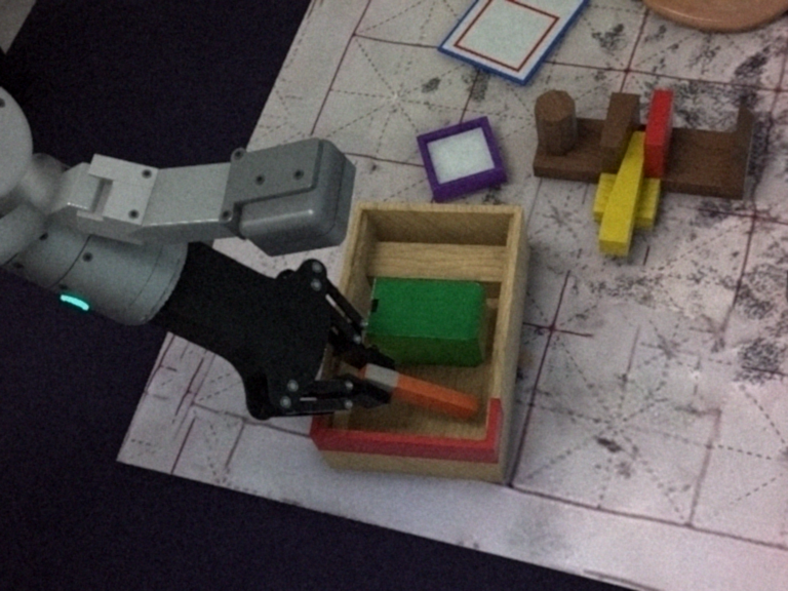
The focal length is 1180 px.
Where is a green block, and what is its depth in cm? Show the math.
Location: (405, 310)
Endpoints: (367, 318), (488, 325)
Apparent size = √((488 − 367)² + (325 − 318)²) = 121 px
Real size ≈ 7.3 cm
Depth = focal length × real size ÷ apparent size = 1180 × 7.3 ÷ 121 = 71.2 cm
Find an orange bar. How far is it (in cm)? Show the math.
Location: (442, 399)
Endpoints: (358, 373), (476, 410)
Apparent size = √((476 − 358)² + (410 − 373)²) = 124 px
Real size ≈ 7.1 cm
Depth = focal length × real size ÷ apparent size = 1180 × 7.1 ÷ 124 = 67.6 cm
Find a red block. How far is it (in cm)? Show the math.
Location: (660, 151)
Endpoints: (650, 176), (666, 90)
Apparent size = √((666 − 650)² + (176 − 90)²) = 87 px
Real size ≈ 5.4 cm
Depth = focal length × real size ÷ apparent size = 1180 × 5.4 ÷ 87 = 73.2 cm
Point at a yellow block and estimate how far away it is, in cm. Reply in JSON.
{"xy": [625, 211], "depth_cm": 71.7}
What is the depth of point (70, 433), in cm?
75.1
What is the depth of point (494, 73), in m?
0.825
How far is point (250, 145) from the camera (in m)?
0.839
